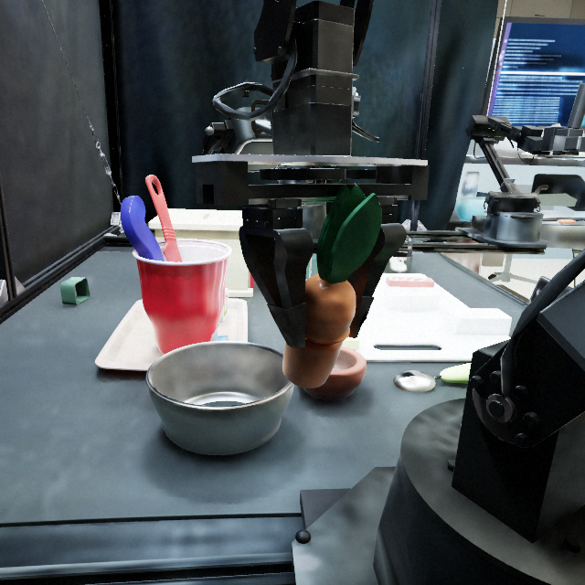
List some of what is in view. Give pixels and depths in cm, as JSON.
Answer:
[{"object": "toy carrot", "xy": [324, 289], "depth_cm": 28.9}, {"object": "metal bowl", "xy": [194, 372], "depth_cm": 43.1}, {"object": "blue utensil", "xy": [135, 218], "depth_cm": 47.3}, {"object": "red block", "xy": [399, 281], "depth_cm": 78.4}]

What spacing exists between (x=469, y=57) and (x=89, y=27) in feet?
2.978

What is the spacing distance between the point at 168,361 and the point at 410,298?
14.88 inches

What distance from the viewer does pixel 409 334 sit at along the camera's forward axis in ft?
1.934

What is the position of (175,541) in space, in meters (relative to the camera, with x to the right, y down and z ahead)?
(-0.069, 0.145, 0.281)

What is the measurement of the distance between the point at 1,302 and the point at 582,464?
24.78 inches

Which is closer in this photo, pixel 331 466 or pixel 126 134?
pixel 331 466

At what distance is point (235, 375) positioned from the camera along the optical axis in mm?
441

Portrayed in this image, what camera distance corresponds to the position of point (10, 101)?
25.98 inches

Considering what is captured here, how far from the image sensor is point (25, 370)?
47.4 cm

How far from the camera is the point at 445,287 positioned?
2.692 feet

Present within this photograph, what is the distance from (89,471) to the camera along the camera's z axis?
0.335m

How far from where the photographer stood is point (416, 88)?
1.189m

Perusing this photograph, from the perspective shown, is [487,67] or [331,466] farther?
[487,67]

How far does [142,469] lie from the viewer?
339mm

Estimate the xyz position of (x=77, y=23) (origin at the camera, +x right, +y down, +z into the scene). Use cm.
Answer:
(-41.3, -51.7, 92.3)

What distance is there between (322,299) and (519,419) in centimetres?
15.0

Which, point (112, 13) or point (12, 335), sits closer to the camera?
point (12, 335)
